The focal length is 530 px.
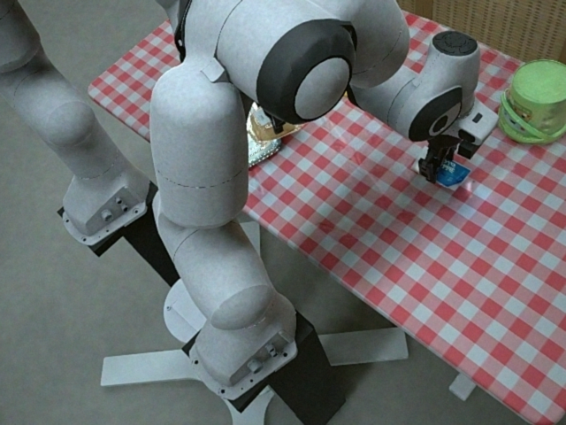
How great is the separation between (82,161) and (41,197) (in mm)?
1396

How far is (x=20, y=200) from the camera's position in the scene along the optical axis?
2343mm

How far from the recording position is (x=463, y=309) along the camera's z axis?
3.312 feet

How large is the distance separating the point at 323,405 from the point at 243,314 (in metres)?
0.900

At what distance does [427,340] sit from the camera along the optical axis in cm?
99.4

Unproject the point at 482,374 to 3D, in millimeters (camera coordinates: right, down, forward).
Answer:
(352, 287, 945)

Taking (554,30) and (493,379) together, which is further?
(554,30)

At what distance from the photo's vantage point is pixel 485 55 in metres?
1.315

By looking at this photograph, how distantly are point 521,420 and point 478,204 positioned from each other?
2.609ft

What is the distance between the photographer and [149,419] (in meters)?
1.746

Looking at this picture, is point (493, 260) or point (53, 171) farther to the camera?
point (53, 171)

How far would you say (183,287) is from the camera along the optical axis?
1.399 m

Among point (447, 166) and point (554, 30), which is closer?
point (447, 166)

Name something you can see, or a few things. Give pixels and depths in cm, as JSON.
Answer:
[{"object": "green plastic bucket", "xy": [539, 88], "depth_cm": 109.3}]

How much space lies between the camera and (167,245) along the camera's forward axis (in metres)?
0.755

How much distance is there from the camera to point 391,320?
1.036 m

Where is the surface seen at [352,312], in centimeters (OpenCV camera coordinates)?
(23.3, 33.4, 179.8)

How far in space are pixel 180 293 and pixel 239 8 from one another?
996 millimetres
